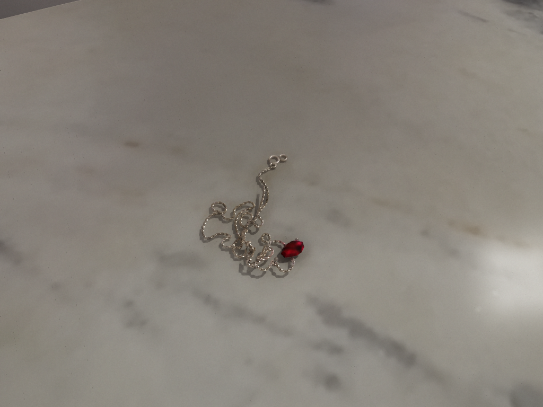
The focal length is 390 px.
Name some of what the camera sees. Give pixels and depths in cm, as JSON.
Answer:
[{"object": "thin necklace", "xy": [289, 250], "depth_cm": 13.9}]

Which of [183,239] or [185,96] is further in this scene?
[185,96]

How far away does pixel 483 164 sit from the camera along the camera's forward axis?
16.9cm

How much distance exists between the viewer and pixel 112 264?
140mm

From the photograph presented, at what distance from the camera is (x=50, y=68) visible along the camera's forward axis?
200 mm

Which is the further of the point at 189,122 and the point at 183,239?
the point at 189,122

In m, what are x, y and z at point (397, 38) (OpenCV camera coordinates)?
(0.071, -0.093, 0.219)

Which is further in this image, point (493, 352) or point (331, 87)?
point (331, 87)

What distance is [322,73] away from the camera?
7.91 inches

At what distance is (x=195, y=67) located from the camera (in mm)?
203

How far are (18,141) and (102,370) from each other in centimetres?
11.2

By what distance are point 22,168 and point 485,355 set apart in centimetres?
18.9

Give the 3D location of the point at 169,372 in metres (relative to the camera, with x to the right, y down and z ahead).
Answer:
(-0.032, 0.052, 0.120)

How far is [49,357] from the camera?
12.2cm

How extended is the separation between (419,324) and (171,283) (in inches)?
3.37

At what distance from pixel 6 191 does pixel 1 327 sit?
58mm

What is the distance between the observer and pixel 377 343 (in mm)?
126

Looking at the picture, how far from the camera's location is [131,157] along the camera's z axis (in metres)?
0.168
